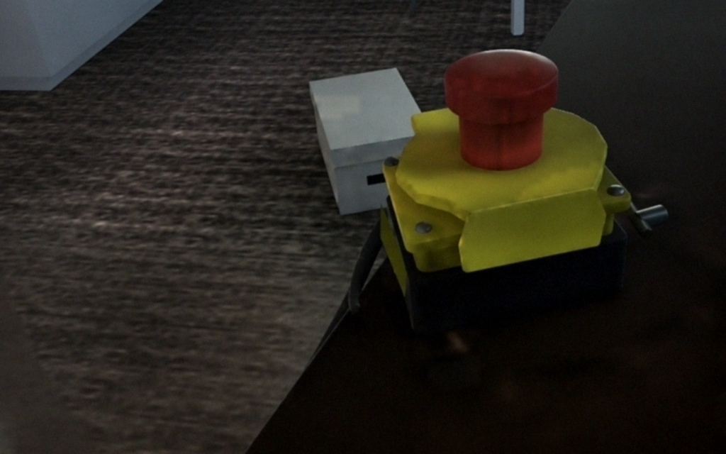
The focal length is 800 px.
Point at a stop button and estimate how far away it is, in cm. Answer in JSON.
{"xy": [545, 197], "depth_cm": 26.4}
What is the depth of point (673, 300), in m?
0.298
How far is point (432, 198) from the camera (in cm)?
27.3
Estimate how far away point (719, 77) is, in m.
0.446
